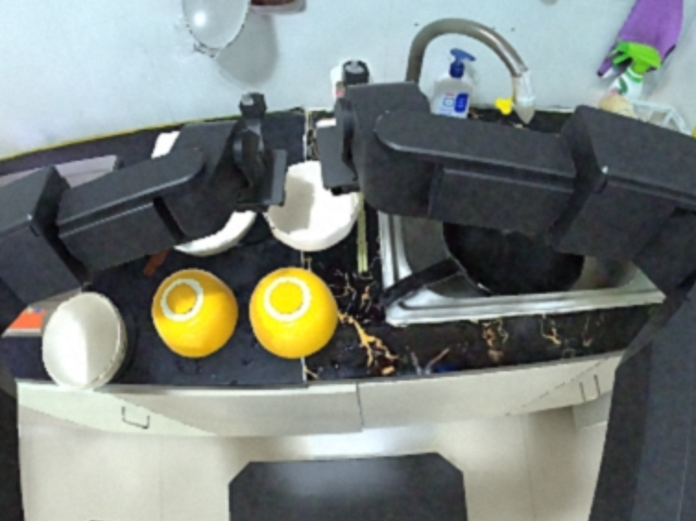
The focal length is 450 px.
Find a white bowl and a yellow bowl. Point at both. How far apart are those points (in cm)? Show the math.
White bowl: at (96, 357), depth: about 61.7 cm
Yellow bowl: at (298, 318), depth: about 60.4 cm
Gap across the image: about 36.0 cm
Depth gap = 61.7 - 60.4 = 1.3 cm
Straight-line distance = sqrt(gap across the image^2 + depth gap^2) = sqrt(36.0^2 + 1.3^2) = 36.0 cm
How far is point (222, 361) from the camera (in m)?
0.64
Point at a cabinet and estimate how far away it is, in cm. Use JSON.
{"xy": [106, 399], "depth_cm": 69.5}
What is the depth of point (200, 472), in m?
1.24
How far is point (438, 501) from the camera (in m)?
1.02
